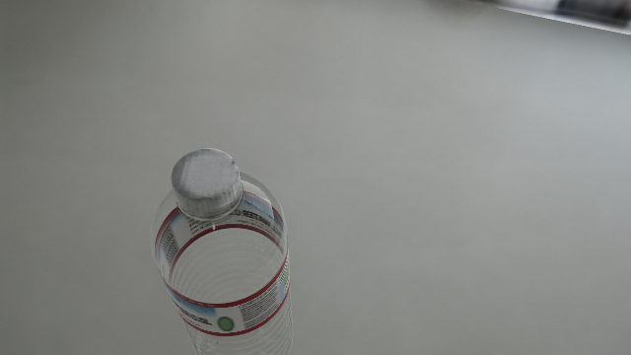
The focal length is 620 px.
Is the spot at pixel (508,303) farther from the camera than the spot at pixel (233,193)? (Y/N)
Y

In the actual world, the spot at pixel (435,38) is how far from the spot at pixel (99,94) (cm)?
About 31.5 cm apart.

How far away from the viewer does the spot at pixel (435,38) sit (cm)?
Looks like 59.5 cm.

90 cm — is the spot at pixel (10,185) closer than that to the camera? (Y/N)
Y

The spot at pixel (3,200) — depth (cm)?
48.5 cm.

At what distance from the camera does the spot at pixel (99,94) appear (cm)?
About 55.3 cm.

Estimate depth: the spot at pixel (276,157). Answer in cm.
Estimated at 51.0 cm.

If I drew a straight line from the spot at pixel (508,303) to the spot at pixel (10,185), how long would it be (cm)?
My estimate is 39.0 cm.

